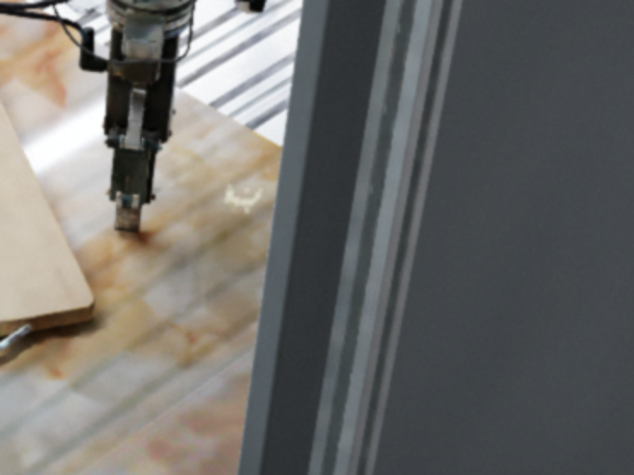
### Tell me the distance from the camera to the spot at pixel x=491, y=412. I need it in feet. Number only.
6.0

### Are the camera and the spot at pixel x=545, y=151 less than 10 feet apart? Answer yes or no.
Yes

### How far off is the spot at pixel x=465, y=233 from whoever took this picture in feet? Number only.
5.3

### The spot at pixel x=583, y=55 is how far from the camera in feet? Number only.
5.3

### Does the spot at pixel x=446, y=175 lie beyond 3 feet of the camera? Answer yes or no.
Yes

### Distance of the spot at pixel x=223, y=158 from the lens in feet? Number only.
6.9

### How far is it from the spot at pixel x=446, y=175 over to the spot at pixel x=223, y=158 in feet? Number only.
1.9

### What's the camera depth reading for the spot at pixel x=616, y=289 in feet? Number only.
6.2

